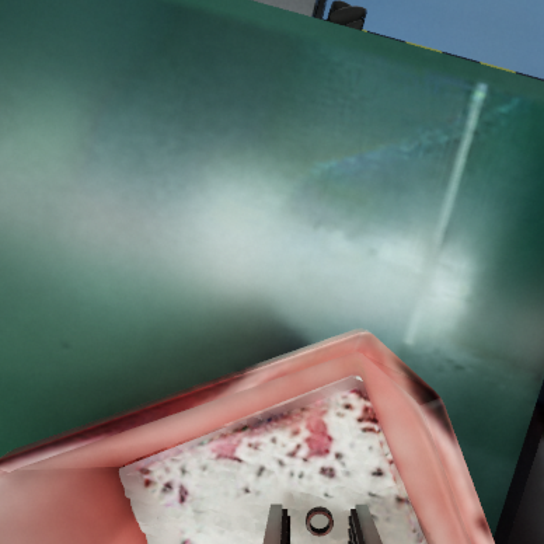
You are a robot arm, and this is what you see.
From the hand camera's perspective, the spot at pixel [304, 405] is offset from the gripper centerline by 4 centimetres up.
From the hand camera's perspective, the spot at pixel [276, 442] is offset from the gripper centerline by 3 centimetres up.
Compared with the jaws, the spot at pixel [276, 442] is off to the left.
